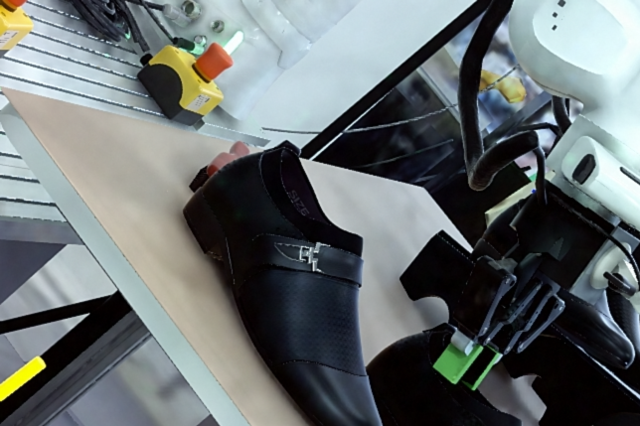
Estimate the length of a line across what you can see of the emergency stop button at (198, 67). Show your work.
True size ~ 10.7 cm
Endpoints: (155, 100), (224, 48)
Size in the image = sqrt((224 - 155)**2 + (100 - 48)**2) = 86 px
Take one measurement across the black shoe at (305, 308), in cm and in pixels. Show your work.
True size ~ 10.5 cm
Endpoints: (250, 339), (362, 277)
Size in the image = sqrt((362 - 250)**2 + (339 - 277)**2) = 128 px
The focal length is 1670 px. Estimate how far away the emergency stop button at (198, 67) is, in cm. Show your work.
Depth = focal length * true size / size in the image = 1670 * 10.7 / 86 = 207.8 cm
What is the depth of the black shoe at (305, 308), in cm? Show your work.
Depth = focal length * true size / size in the image = 1670 * 10.5 / 128 = 137.0 cm
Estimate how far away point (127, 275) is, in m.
1.187
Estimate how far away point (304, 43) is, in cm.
220.3
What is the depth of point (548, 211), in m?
1.284
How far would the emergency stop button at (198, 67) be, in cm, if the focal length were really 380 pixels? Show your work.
Depth = focal length * true size / size in the image = 380 * 10.7 / 86 = 47.3 cm
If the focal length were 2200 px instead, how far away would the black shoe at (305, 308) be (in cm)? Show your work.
Depth = focal length * true size / size in the image = 2200 * 10.5 / 128 = 180.5 cm
